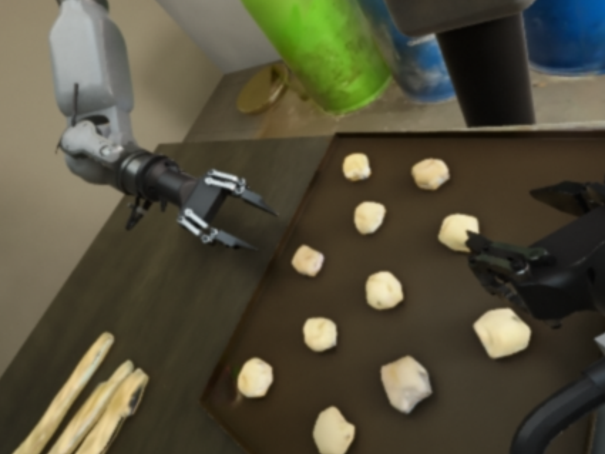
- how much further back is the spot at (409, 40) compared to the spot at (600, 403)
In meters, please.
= 1.393
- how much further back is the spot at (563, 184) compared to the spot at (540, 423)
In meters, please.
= 0.173
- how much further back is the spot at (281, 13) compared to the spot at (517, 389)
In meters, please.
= 1.267
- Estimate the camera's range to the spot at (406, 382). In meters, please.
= 0.336
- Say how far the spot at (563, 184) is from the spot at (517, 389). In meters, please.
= 0.179
